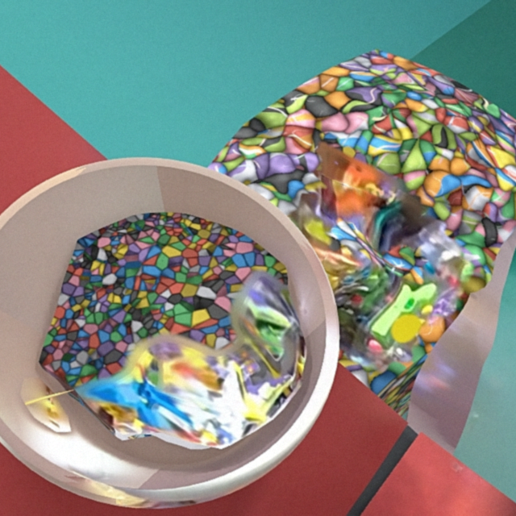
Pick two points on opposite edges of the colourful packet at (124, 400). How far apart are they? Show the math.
Physical size ≈ 9.3 cm
Edges: (101, 423), (163, 363)
Size in pixels = sqrt((163 - 101)^2 + (423 - 363)^2) = 86 px
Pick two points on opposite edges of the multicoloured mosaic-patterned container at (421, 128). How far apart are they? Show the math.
Physical size ≈ 16.5 cm
Edges: (397, 102), (457, 167)
Size in pixels = sqrt((457 - 397)^2 + (167 - 102)^2) = 88 px
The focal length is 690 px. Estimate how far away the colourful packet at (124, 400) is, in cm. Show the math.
Distance from the camera = focal length * physical size / size in pixels = 690 * 9.3 / 86 = 74.6 cm
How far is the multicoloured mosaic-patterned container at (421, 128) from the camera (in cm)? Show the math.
Distance from the camera = focal length * physical size / size in pixels = 690 * 16.5 / 88 = 129.4 cm
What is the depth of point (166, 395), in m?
0.711
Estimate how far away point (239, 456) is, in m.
0.685
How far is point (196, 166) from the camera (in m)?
0.815
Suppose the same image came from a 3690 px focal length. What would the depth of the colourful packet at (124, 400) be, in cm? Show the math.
Distance from the camera = focal length * physical size / size in pixels = 3690 * 9.3 / 86 = 399.0 cm
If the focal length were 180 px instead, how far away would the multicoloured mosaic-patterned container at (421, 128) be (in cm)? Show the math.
Distance from the camera = focal length * physical size / size in pixels = 180 * 16.5 / 88 = 33.8 cm
